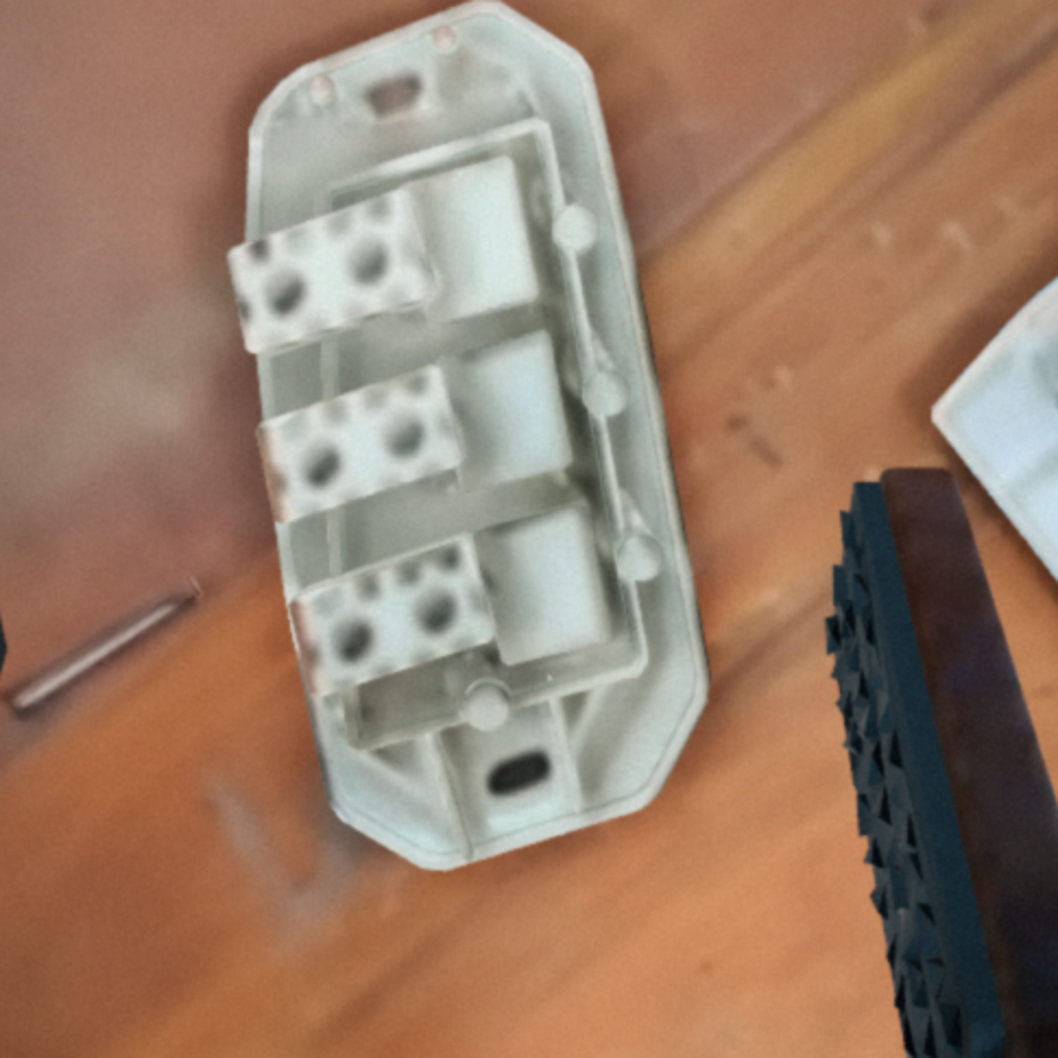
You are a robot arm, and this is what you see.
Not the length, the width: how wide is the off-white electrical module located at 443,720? 5.0 cm, roughly.
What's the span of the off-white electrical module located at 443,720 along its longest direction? Around 10.2 cm long.
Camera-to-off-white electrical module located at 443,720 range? Its depth is about 23.7 cm.
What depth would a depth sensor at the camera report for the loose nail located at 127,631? It's about 25.5 cm away.
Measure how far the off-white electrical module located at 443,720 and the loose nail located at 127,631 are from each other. It comes to 4.6 cm.
